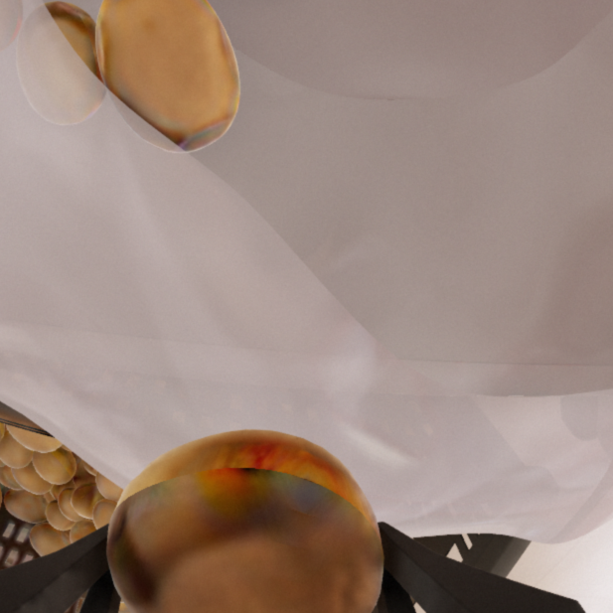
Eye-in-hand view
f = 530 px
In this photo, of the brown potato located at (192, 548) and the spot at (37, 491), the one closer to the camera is the brown potato located at (192, 548).
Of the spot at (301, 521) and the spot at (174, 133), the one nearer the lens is the spot at (301, 521).
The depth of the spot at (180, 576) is 102 mm.
